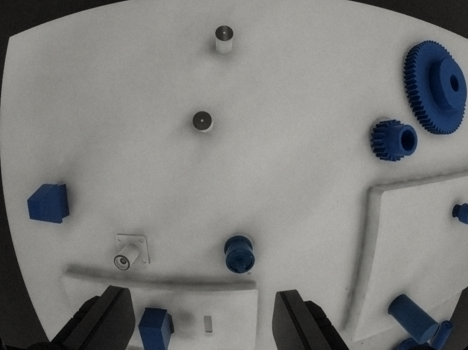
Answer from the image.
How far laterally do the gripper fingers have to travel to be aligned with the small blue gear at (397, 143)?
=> 93 millimeters to the right
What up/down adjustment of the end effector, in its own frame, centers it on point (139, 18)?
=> 132 millimeters up
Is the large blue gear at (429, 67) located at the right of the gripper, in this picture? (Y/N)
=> Y
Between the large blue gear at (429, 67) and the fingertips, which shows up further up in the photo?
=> the large blue gear at (429, 67)
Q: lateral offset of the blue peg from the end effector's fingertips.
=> 119 millimeters to the right
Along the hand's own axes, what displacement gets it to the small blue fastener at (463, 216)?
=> 159 millimeters to the right; 19 millimeters up; 16 millimeters forward
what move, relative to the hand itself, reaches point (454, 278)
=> 192 millimeters to the right; 41 millimeters down; 28 millimeters forward
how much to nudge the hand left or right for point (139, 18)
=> 37 millimeters to the left
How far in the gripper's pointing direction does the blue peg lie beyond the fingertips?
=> around 13 millimeters
